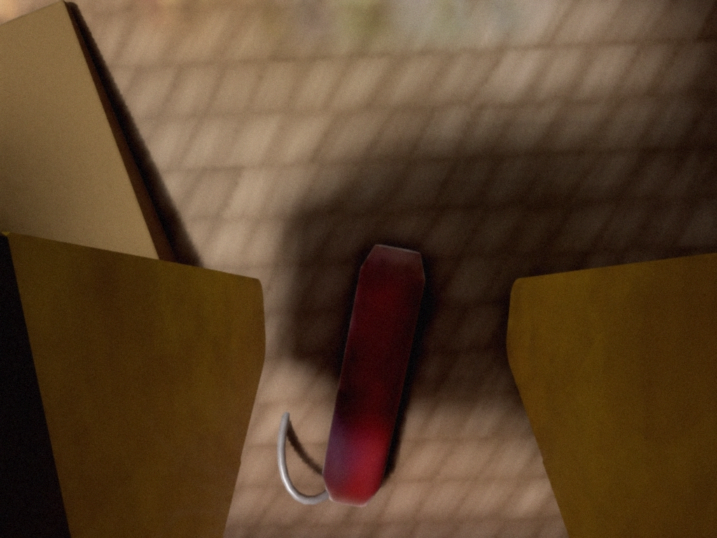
range point (428, 345) to the slim red bar at (363, 440) ... 0.024 metres
lens-to-slim red bar at (363, 440) distance ... 0.105 metres
depth at point (451, 439) ... 0.114 metres
point (158, 253) depth estimate ... 0.099 metres
measured depth of point (452, 531) ... 0.117 metres
foreground pick, point (213, 470) vs point (706, 373) ... Point (706, 373)
lens-to-point (349, 81) distance ... 0.101 metres
point (428, 345) depth value ... 0.110 metres
